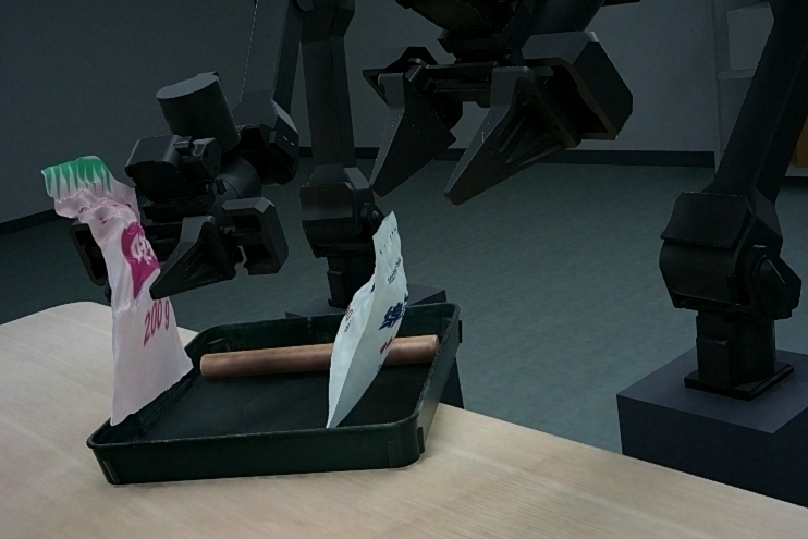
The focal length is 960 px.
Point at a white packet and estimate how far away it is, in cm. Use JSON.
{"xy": [367, 333], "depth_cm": 74.5}
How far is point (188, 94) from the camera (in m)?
0.82
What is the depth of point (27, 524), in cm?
74.4
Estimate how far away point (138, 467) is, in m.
0.77
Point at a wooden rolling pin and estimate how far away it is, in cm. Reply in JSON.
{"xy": [212, 368], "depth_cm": 95.3}
